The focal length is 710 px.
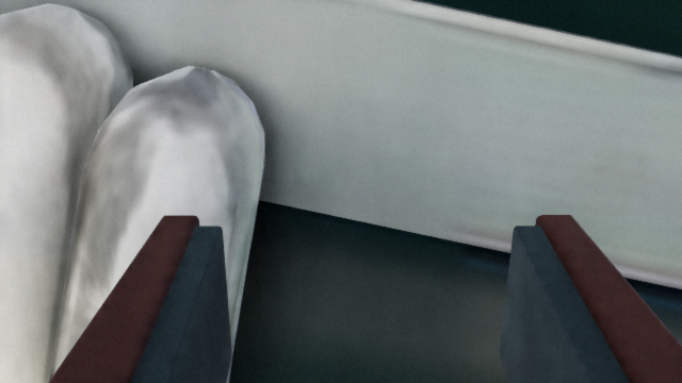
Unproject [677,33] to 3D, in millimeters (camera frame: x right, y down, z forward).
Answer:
(78, -37, 164)

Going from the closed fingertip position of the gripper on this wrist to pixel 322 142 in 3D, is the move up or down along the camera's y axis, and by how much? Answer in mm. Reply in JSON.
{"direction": "up", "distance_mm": 24}

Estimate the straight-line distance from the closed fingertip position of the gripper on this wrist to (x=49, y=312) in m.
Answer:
0.07

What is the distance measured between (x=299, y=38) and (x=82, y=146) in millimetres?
53

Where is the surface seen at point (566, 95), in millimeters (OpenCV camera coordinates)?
(50, -22, 158)

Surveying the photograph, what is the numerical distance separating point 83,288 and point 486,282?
0.281 feet

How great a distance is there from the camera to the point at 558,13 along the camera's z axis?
16.4 cm

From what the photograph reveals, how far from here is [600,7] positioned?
164 mm

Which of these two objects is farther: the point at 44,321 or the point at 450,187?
the point at 450,187

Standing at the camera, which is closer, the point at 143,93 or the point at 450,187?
the point at 143,93

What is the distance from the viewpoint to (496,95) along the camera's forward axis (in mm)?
158

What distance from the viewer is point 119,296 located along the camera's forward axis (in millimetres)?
68

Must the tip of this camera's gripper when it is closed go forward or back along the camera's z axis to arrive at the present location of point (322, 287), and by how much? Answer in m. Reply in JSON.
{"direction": "forward", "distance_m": 0.071}

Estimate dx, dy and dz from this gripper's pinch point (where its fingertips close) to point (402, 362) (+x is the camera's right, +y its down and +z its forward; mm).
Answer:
(11, 26, 72)

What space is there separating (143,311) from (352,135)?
3.86 inches

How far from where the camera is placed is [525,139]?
6.25 inches

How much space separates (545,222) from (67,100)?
0.294ft

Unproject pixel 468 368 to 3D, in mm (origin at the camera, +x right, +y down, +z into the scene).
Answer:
(29, 40, 160)

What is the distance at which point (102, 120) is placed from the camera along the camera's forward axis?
0.14 metres

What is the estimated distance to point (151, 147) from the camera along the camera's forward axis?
0.411ft

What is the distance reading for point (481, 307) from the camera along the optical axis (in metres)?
0.16

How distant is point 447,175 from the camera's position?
159 mm

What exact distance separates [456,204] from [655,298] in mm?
50

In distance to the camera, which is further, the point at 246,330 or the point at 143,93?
the point at 246,330

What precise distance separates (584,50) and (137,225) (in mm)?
103
